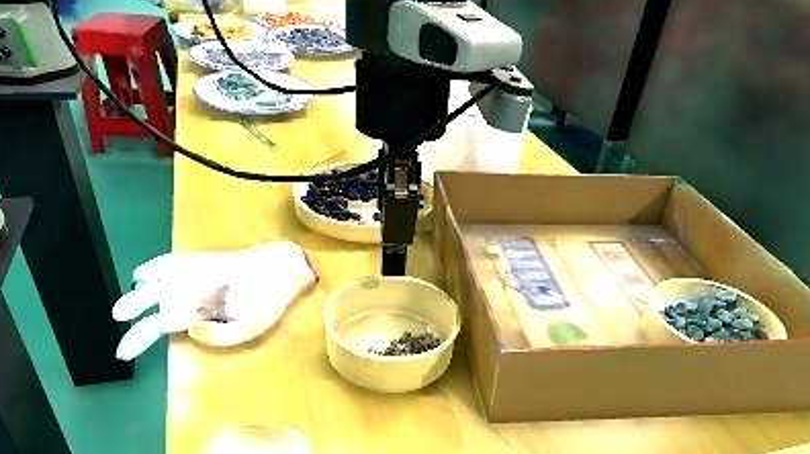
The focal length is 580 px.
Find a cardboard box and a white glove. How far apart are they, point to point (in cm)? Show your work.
Cardboard box: at (590, 279), depth ≈ 64.6 cm
White glove: at (275, 275), depth ≈ 57.9 cm
Gap across the image ≈ 33.6 cm
Depth gap = 64.6 − 57.9 = 6.7 cm
Straight-line distance = √(gap across the image² + depth gap²) = √(33.6² + 6.7²) = 34.3 cm
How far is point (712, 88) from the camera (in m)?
1.625
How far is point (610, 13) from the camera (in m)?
1.914
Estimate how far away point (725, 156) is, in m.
1.614
